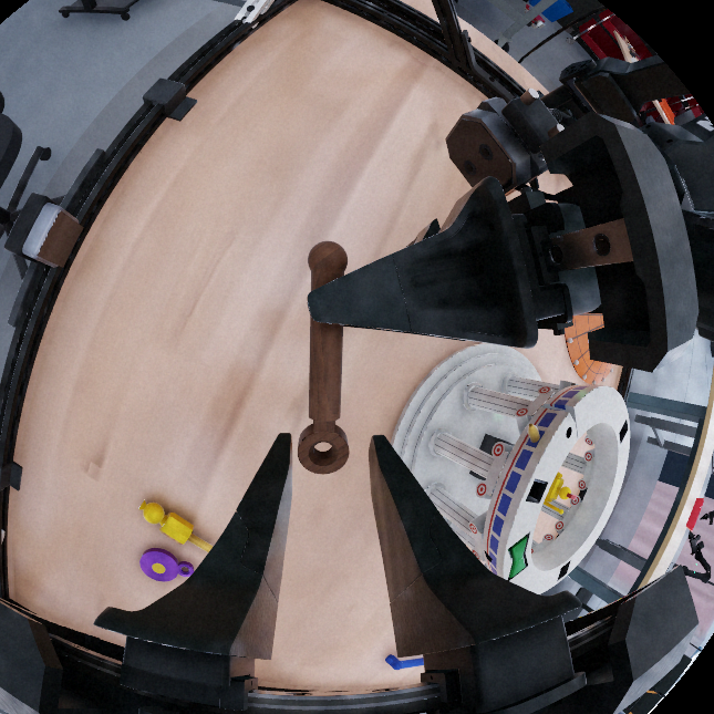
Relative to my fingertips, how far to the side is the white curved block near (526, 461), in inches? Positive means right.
5
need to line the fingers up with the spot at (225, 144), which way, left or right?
left
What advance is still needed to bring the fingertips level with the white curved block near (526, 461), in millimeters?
28
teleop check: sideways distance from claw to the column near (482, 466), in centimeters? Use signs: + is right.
12
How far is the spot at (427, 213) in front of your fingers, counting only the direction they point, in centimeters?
24
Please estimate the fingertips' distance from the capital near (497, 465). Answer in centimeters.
15
